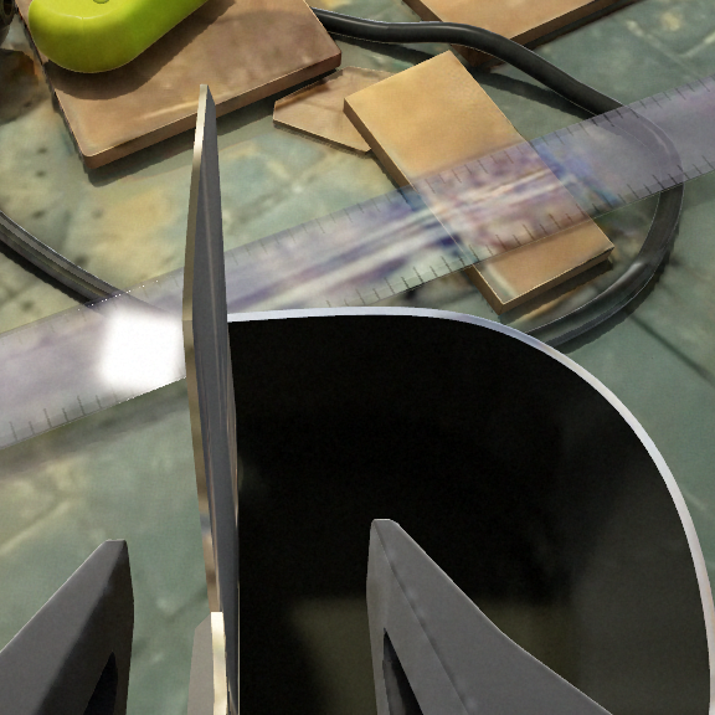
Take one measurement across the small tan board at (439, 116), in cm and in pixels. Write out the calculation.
Real size ≈ 4.7 cm
Edges: (371, 148), (487, 95)
Apparent size = √((487 - 371)² + (148 - 95)²) = 128 px
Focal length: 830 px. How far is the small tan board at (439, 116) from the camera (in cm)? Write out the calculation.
Distance = focal length × real size / apparent size = 830 × 4.7 / 128 = 30.5 cm
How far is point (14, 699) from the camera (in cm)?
7.4
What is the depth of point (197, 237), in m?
0.09
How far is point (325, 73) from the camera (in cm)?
31.3
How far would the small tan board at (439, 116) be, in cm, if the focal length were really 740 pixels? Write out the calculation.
Distance = focal length × real size / apparent size = 740 × 4.7 / 128 = 27.2 cm
